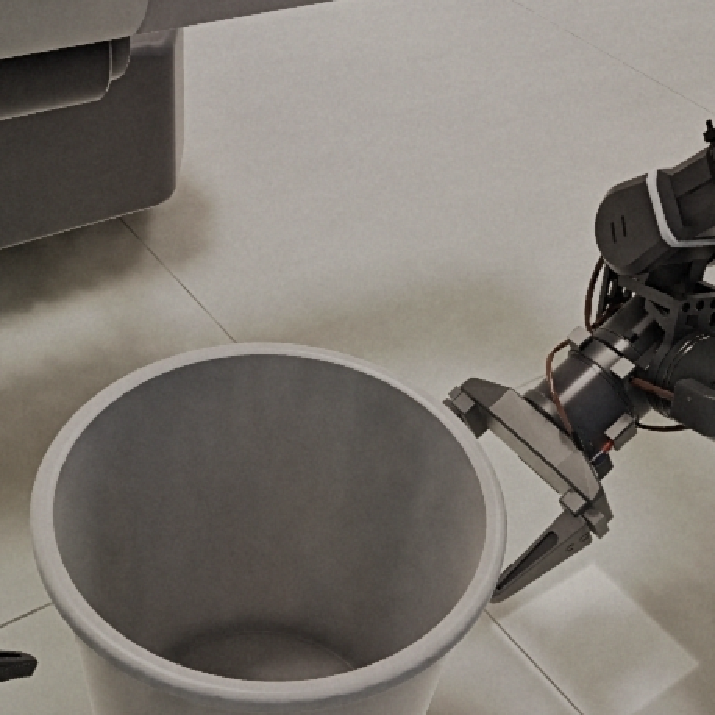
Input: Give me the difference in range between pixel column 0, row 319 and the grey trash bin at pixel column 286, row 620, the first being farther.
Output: Approx. 22.8 centimetres.
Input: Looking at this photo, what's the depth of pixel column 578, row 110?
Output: Approx. 140.3 centimetres.
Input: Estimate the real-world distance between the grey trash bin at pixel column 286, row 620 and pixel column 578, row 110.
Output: Approx. 89.8 centimetres.
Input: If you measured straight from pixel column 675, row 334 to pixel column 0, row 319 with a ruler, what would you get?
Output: Approx. 61.7 centimetres.
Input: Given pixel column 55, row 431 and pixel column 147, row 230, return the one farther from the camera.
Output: Pixel column 147, row 230.
